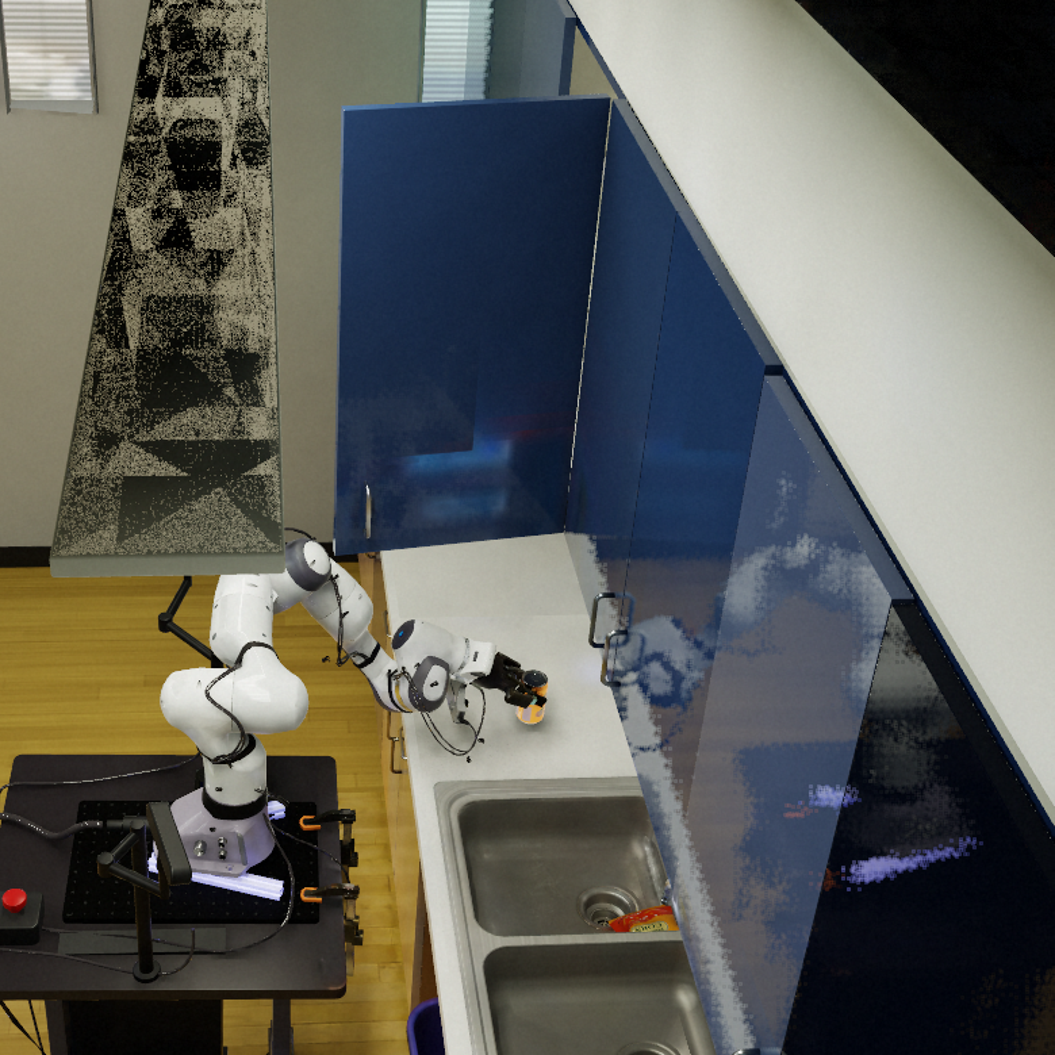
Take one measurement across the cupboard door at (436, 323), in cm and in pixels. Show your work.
True span ≈ 43.7 cm
Edges: (337, 322), (585, 326)
Apparent span = √((585 − 337)² + (326 − 322)²) = 248 px
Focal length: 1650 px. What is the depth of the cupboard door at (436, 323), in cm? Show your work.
Depth = focal length × true span ÷ apparent span = 1650 × 43.7 ÷ 248 = 290.7 cm
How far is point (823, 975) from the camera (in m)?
1.683
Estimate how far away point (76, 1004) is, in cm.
332.7
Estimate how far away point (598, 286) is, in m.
2.733
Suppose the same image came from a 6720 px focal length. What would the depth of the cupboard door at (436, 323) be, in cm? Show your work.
Depth = focal length × true span ÷ apparent span = 6720 × 43.7 ÷ 248 = 1184.1 cm
